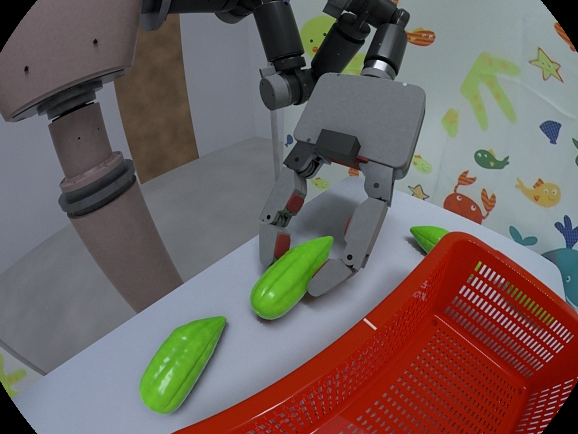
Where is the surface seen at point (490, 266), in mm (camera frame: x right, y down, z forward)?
(213, 53, 172)

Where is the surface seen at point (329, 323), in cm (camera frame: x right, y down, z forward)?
(4.8, 12.5, 24.6)

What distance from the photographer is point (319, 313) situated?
0.845ft

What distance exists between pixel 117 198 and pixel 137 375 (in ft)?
0.87

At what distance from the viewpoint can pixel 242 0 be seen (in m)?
0.33

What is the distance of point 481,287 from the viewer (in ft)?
0.59

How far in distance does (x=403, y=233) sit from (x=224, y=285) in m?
0.30

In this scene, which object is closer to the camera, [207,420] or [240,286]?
[207,420]

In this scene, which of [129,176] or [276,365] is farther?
[129,176]

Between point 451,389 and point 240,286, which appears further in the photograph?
point 240,286

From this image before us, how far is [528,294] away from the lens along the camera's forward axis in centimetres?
13.2

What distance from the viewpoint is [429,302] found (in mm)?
207

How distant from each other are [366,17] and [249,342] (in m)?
0.47

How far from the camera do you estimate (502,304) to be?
158 mm

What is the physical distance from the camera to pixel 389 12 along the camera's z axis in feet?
0.72

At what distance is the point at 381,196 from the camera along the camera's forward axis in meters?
0.21

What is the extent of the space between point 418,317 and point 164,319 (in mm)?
304
